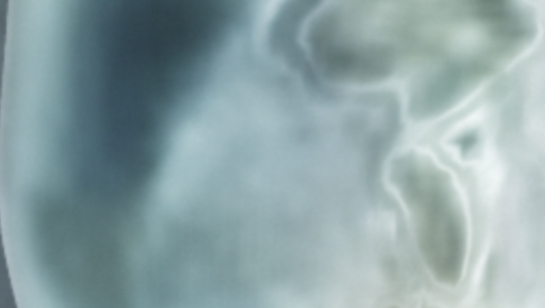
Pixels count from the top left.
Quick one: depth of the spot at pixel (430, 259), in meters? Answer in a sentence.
From the lens, the spot at pixel (430, 259) is about 0.093 m away.
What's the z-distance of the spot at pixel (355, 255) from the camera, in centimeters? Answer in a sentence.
The estimated depth of the spot at pixel (355, 255) from the camera is 9.4 cm.
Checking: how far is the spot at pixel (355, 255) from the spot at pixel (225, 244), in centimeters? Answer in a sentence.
Measured in 3D, the distance from the spot at pixel (355, 255) to the spot at pixel (225, 244) is 1.2 cm.
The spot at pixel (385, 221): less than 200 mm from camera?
Yes
